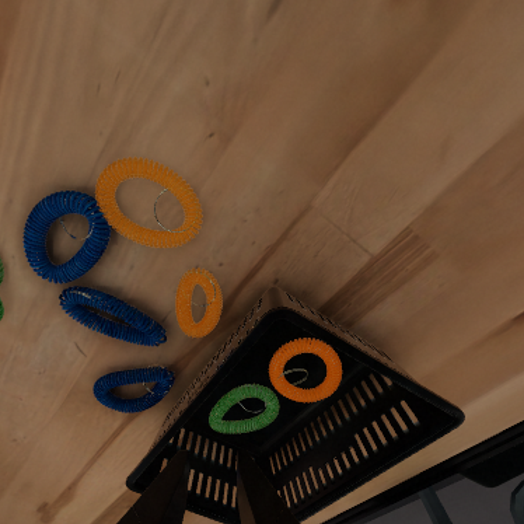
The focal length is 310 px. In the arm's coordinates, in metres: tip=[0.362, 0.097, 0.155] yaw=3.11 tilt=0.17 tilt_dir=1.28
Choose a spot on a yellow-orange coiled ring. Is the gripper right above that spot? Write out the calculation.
Yellow-orange coiled ring: at (105, 199)
Going straight down, the gripper lands at: (221, 349)
Error right in the image ~ -0.055 m
Error up in the image ~ 0.087 m
Image right, in the arm's axes = (cos(yaw), sin(yaw)) = (cos(3.11), sin(3.11)) = (-1.000, 0.032)
Image up, in the arm's axes = (-sin(yaw), cos(yaw)) = (-0.032, -1.000)
Move = error right * image right + error up * image up = -0.055 * (-1.000, 0.032) + 0.087 * (-0.032, -1.000) = (0.052, -0.089) m
New position = tip + move = (0.362, 0.097) + (0.052, -0.089) = (0.414, 0.008) m
Length of the move = sqrt(0.052**2 + (-0.089)**2) = 0.103 m
Lined up (within 0.02 m)? 0.103 >= 0.02, so no
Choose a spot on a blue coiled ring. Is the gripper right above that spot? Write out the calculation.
Blue coiled ring: at (73, 201)
Going straight down, the gripper lands at: (221, 349)
Error right in the image ~ -0.070 m
Error up in the image ~ 0.087 m
Image right, in the arm's axes = (cos(yaw), sin(yaw)) = (cos(3.11), sin(3.11)) = (-1.000, 0.032)
Image up, in the arm's axes = (-sin(yaw), cos(yaw)) = (-0.032, -1.000)
Move = error right * image right + error up * image up = -0.070 * (-1.000, 0.032) + 0.087 * (-0.032, -1.000) = (0.067, -0.089) m
New position = tip + move = (0.362, 0.097) + (0.067, -0.089) = (0.429, 0.008) m
Length of the move = sqrt(0.067**2 + (-0.089)**2) = 0.111 m
Lined up (within 0.02 m)? 0.111 >= 0.02, so no
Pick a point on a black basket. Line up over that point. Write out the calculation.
Black basket: at (224, 371)
Going straight down, the gripper lands at: (221, 349)
Error right in the image ~ 0.003 m
Error up in the image ~ 0.025 m, ignoring height (the point only appears below the landing spot because of the viewpoint)
Image right, in the arm's axes = (cos(yaw), sin(yaw)) = (cos(3.11), sin(3.11)) = (-1.000, 0.032)
Image up, in the arm's axes = (-sin(yaw), cos(yaw)) = (-0.032, -1.000)
Move = error right * image right + error up * image up = 0.003 * (-1.000, 0.032) + 0.025 * (-0.032, -1.000) = (-0.004, -0.025) m
New position = tip + move = (0.362, 0.097) + (-0.004, -0.025) = (0.358, 0.072) m
Length of the move = sqrt((-0.004)**2 + (-0.025)**2) = 0.025 m
Lined up before the move (within 0.02 m)? 0.025 >= 0.02, so no
